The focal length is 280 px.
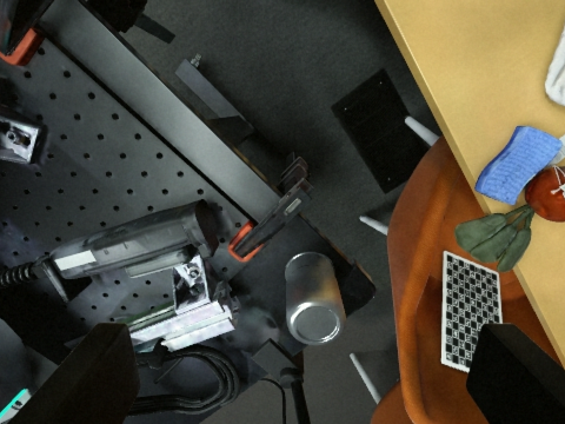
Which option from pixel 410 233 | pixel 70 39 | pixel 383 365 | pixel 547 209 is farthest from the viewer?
pixel 383 365

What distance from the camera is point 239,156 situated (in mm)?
285

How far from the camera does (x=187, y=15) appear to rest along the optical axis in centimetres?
102.2

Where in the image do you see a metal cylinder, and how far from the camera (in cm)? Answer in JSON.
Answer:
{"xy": [324, 324], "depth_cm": 25.1}

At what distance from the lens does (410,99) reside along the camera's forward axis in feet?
3.65

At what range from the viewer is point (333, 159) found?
3.916ft

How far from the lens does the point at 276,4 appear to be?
100.8 centimetres

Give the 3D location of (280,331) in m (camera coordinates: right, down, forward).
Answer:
(-0.002, 0.152, 0.360)

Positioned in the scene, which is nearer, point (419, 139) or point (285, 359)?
point (285, 359)

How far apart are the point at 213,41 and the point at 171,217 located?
3.382 ft

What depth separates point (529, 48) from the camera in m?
0.40

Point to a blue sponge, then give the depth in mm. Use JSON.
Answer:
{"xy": [512, 172], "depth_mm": 433}

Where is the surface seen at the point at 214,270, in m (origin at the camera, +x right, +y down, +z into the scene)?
(-0.076, 0.065, 0.315)

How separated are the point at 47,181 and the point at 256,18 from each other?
1.01 metres

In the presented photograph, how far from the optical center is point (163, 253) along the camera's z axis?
0.874 feet

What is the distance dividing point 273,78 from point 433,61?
79.0cm

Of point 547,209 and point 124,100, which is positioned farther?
point 547,209

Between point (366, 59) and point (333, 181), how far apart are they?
1.571 feet

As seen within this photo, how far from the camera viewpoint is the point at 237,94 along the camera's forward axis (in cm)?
111.1
